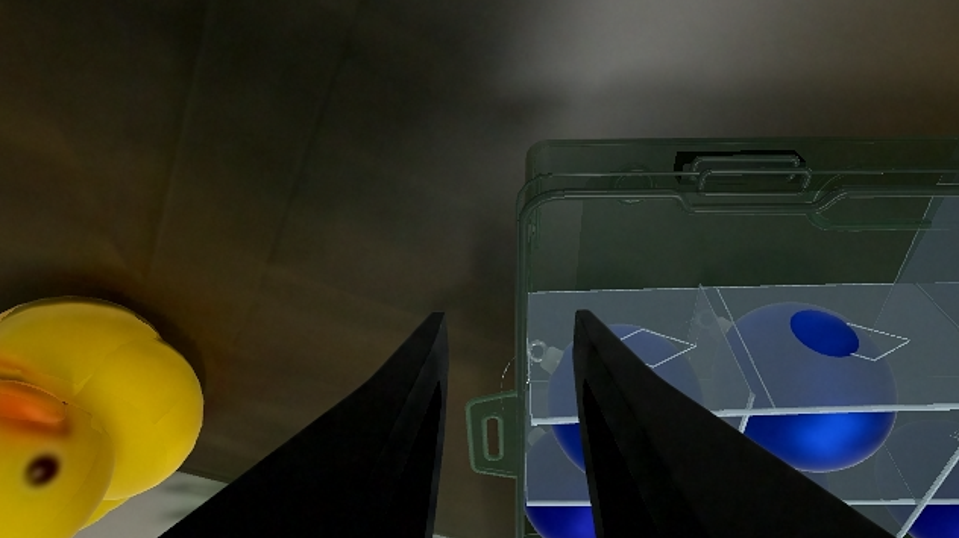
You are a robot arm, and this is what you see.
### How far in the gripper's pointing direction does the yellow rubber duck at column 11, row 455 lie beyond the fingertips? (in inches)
0.6

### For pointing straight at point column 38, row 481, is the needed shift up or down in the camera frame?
down

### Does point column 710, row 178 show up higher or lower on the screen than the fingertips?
higher

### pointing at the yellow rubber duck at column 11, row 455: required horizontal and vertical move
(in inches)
5.9 left; 2.3 down

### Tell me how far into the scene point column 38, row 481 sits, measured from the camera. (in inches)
6.2

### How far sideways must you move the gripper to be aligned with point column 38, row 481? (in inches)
5.6 left

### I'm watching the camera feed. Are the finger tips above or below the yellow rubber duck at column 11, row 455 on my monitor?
above

